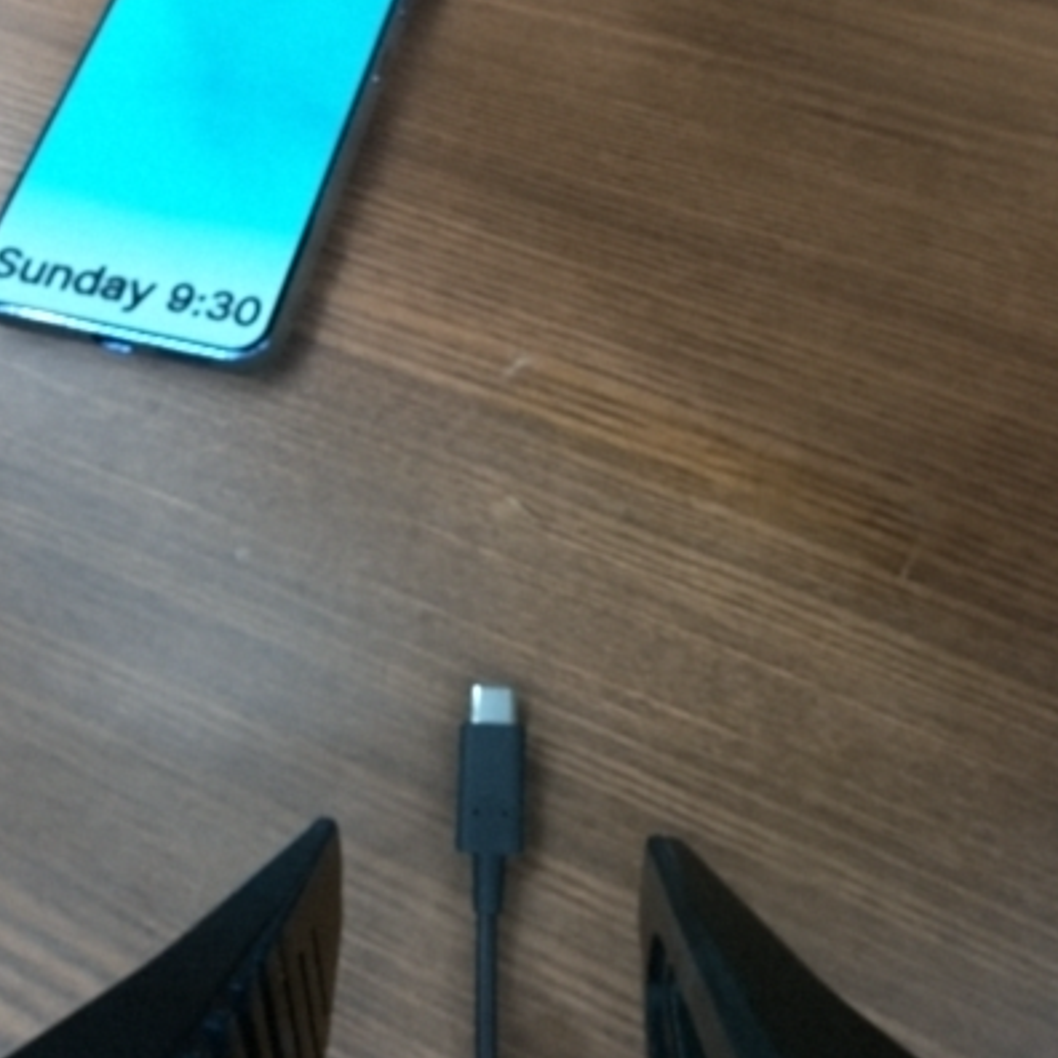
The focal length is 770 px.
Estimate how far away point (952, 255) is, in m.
0.17
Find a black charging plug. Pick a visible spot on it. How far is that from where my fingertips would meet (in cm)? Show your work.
Where the fingertips would meet: pixel (489, 868), depth ≈ 9.7 cm
Black charging plug: pixel (479, 792), depth ≈ 13.2 cm
Forward = object depth − fingertip depth = 13.2 − 9.7 = 3.5 cm
Right of the fingertips ≈ -0.1 cm
Down from the fingertips ≈ -0.2 cm
Total distance = √(forward² + right² + down²) = √(3.5² + (-0.1)² + (-0.2)²) = 3.5 cm
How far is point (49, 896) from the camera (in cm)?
13.6
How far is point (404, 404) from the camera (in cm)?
16.2
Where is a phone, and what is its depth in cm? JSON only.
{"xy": [121, 207], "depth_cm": 17.0}
